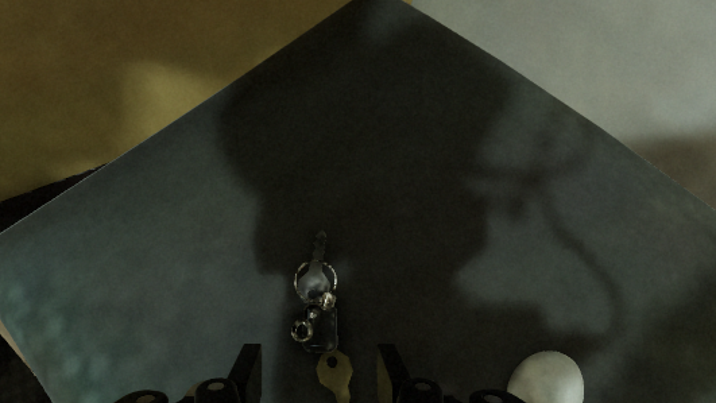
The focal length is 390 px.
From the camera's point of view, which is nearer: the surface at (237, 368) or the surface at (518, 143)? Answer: surface at (237, 368)
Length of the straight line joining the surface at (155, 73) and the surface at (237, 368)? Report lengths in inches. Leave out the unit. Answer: 26.4
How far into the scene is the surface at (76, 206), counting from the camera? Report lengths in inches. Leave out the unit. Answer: 10.4
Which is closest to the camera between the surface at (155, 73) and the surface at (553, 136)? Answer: surface at (553, 136)
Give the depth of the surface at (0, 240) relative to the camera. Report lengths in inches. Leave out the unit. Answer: 10.2
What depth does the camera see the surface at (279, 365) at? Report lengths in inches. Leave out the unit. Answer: 8.4
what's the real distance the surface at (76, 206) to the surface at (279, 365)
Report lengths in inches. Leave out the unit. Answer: 7.6
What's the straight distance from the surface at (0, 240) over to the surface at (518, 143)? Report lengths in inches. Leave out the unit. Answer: 15.0
